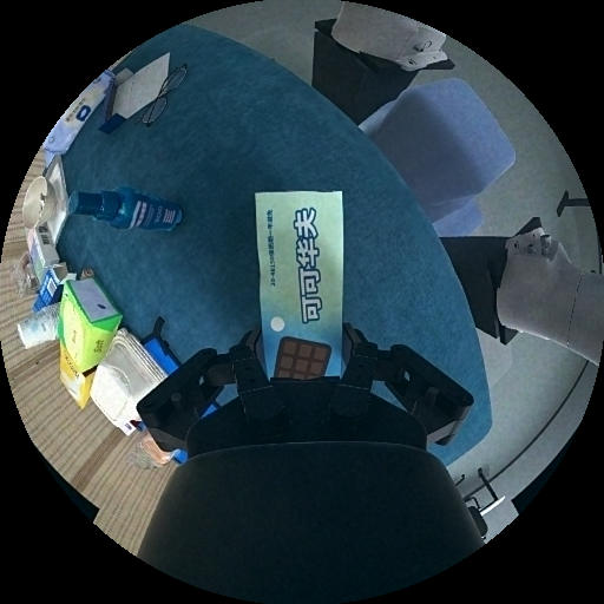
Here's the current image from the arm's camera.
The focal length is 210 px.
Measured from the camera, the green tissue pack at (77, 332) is 189 mm away.
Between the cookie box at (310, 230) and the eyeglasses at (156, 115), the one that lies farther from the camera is the eyeglasses.
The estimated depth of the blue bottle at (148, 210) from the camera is 153 mm.
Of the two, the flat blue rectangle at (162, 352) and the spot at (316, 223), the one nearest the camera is the spot at (316, 223).
